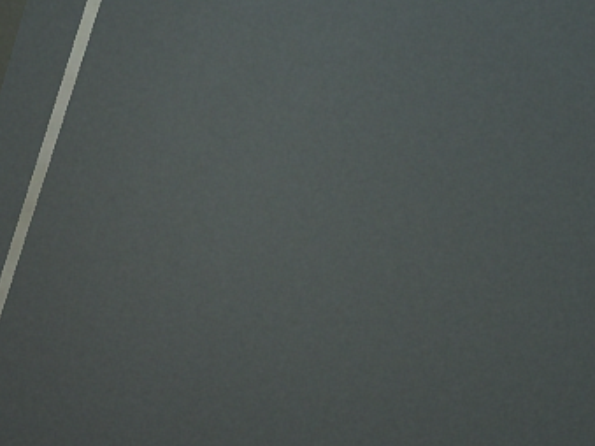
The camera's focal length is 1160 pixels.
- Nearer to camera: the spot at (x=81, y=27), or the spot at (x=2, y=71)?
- the spot at (x=81, y=27)
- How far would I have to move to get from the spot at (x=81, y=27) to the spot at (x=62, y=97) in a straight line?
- 0.009 meters
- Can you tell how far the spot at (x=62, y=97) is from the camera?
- 0.140 meters
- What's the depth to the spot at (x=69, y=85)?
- 0.140 meters
